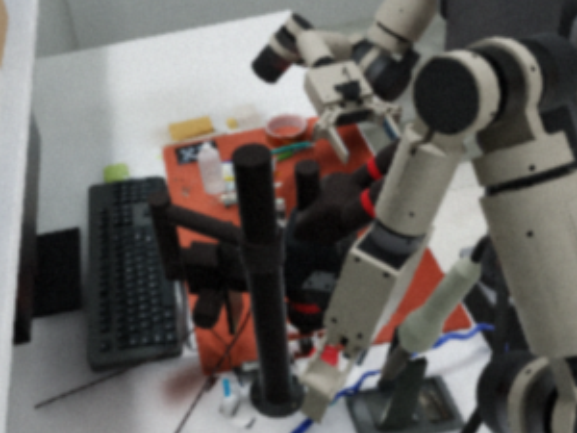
The spot at pixel (108,174) has a depth from the camera of 149 cm.
The dark grey tool stand located at (381,407) has a depth from the camera of 105 cm.
The soldering tool handle located at (414,335) has a depth from the camera of 94 cm.
